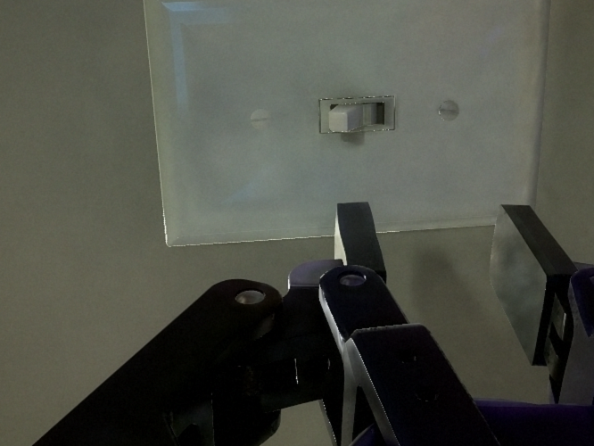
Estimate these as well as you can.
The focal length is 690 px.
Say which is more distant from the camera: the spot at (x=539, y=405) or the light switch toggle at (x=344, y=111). The light switch toggle at (x=344, y=111).
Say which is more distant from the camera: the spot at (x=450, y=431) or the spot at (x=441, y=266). The spot at (x=441, y=266).
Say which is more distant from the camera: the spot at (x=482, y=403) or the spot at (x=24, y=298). The spot at (x=24, y=298).
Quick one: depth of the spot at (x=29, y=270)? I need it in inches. 8.8 inches.
